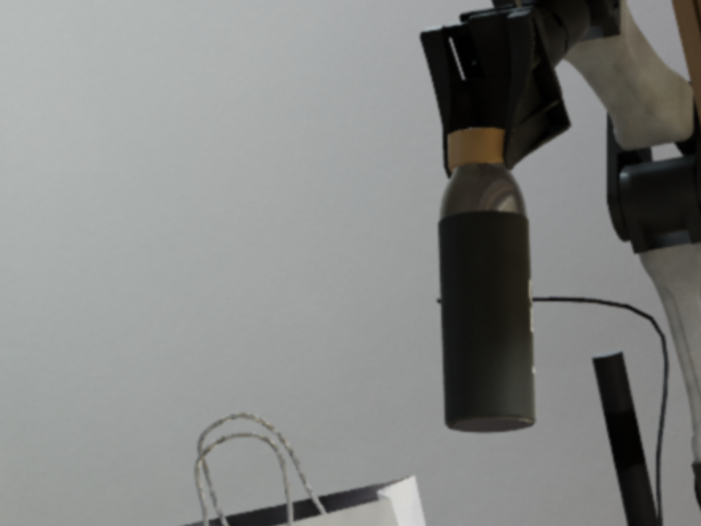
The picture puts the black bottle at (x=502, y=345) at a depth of 444 cm.
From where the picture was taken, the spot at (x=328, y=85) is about 648 cm away.
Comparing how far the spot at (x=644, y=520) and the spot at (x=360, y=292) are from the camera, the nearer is the spot at (x=644, y=520).
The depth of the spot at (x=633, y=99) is 479 cm.
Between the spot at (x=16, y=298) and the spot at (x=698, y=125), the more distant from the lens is the spot at (x=16, y=298).
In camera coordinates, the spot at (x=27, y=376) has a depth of 613 cm.
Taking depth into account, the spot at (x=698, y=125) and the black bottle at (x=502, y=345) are 48 cm apart.
